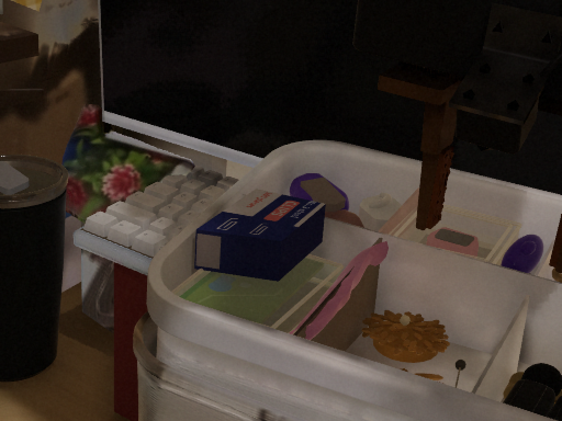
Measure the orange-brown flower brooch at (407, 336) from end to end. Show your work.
Real size ≈ 4.2 cm
Endpoints: (362, 334), (447, 339)
Apparent size = √((447 − 362)² + (339 − 334)²) = 85 px
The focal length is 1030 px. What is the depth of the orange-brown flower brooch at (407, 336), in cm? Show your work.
Depth = focal length × real size ÷ apparent size = 1030 × 4.2 ÷ 85 = 50.9 cm
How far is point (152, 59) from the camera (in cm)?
79.4
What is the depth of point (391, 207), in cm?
56.2
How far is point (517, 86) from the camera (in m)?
0.362
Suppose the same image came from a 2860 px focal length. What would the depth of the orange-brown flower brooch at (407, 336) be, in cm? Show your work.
Depth = focal length × real size ÷ apparent size = 2860 × 4.2 ÷ 85 = 141.3 cm
